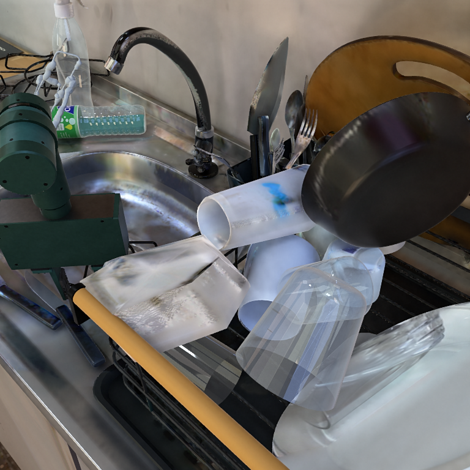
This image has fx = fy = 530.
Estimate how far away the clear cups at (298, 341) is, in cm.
49.4
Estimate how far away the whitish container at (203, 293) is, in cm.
49.0
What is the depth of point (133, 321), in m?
0.44
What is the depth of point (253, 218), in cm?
52.5
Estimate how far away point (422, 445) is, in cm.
38.4
